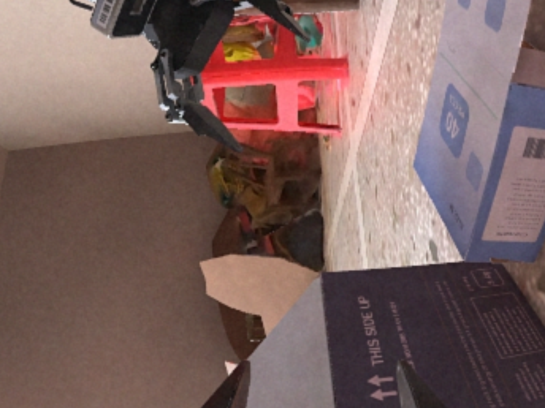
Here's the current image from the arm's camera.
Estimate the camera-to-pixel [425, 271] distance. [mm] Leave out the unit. 318
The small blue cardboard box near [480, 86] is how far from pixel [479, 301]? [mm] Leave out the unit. 157
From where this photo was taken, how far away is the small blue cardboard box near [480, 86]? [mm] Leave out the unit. 217
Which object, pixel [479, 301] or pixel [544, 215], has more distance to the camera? pixel [479, 301]
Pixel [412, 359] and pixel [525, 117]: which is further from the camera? pixel [412, 359]
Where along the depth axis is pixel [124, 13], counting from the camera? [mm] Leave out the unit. 276
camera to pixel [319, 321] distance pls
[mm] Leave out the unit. 285
